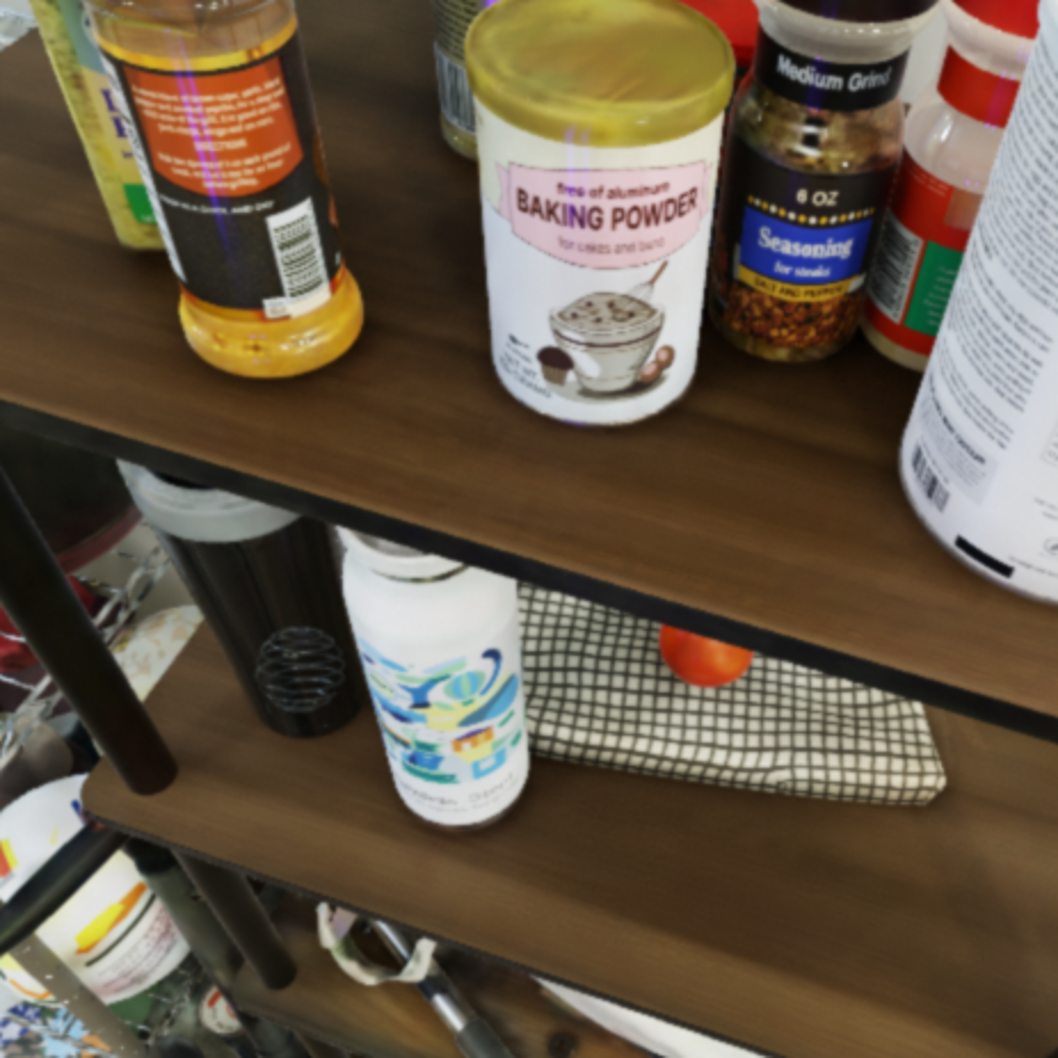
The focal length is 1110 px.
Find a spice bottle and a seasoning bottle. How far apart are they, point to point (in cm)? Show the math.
Spice bottle: pixel (273, 204), depth ≈ 30.4 cm
Seasoning bottle: pixel (835, 122), depth ≈ 30.6 cm
Difference across the image ≈ 15.6 cm
Depth difference = 30.6 − 30.4 = 0.2 cm
Distance = √(difference across the image² + depth difference²) = √(15.6² + 0.2²) = 15.6 cm
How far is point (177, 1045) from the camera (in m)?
1.113
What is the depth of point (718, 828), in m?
0.654
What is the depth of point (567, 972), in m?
0.597
